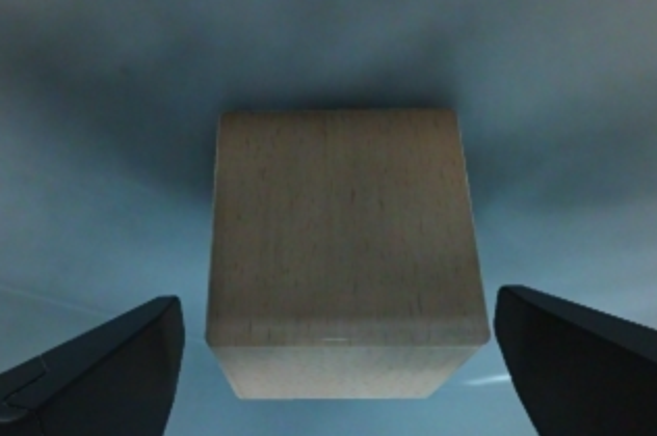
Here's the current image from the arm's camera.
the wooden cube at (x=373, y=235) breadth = 4.4 cm
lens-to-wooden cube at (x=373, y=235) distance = 8.9 cm
